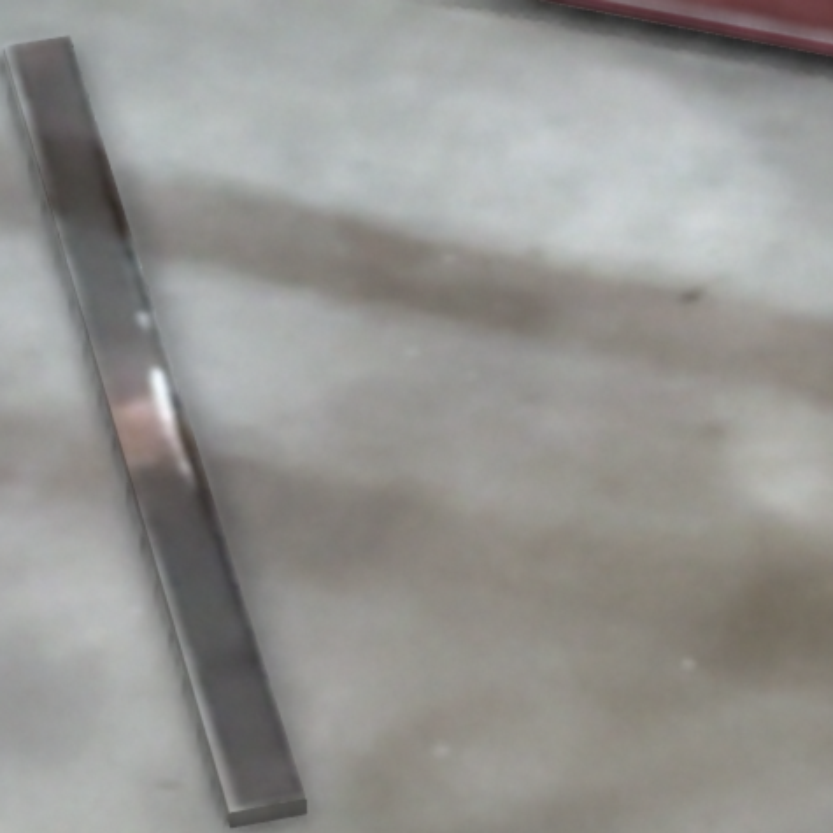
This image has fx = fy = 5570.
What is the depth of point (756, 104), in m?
1.361
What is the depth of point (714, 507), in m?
1.261
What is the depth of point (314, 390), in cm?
129.0
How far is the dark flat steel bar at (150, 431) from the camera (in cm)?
130.2
